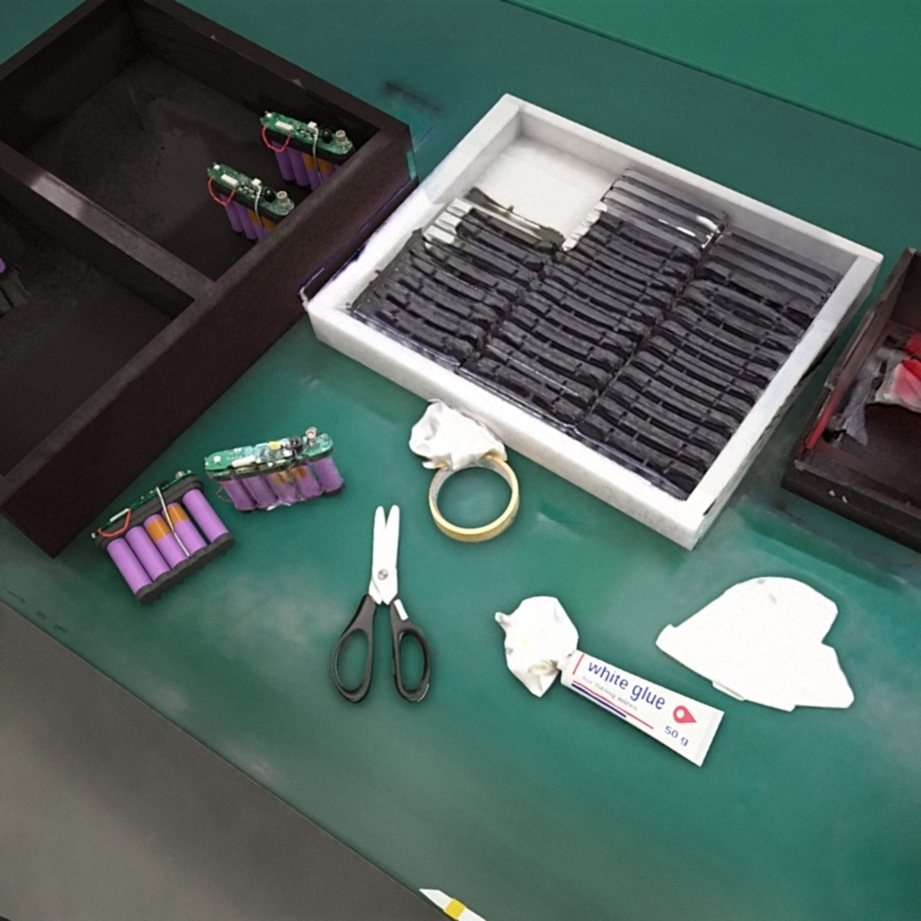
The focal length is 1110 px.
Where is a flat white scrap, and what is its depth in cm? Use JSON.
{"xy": [790, 658], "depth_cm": 95.6}
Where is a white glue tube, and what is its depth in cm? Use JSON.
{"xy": [626, 696], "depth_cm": 93.4}
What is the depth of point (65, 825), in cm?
171.1
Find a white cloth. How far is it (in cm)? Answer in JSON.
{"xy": [440, 425], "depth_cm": 108.7}
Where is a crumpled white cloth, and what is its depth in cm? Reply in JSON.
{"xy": [527, 658], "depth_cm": 96.1}
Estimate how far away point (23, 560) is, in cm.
108.0
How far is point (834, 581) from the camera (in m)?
0.99
